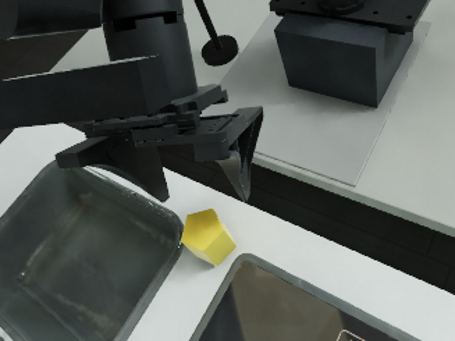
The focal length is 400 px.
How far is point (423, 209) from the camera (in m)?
0.463
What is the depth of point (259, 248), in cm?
36.5
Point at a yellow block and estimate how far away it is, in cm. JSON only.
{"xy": [196, 237], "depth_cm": 34.7}
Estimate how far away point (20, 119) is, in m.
0.206
